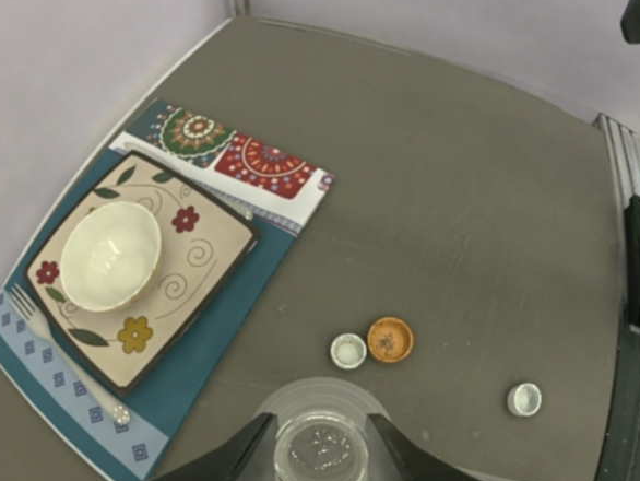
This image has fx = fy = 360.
[INFO] nearer jaws the orange bottle cap at pixel <388, 347> vs the silver fork at pixel <38, 325>: the orange bottle cap
[INFO] the white bottle cap at pixel <352, 354> side relative to gripper (left/right): right
[INFO] the white bowl at pixel <127, 256> L/R of the jaws: left
[INFO] approach-axis distance from the fingertips to the white bowl at pixel <127, 256>: 221mm
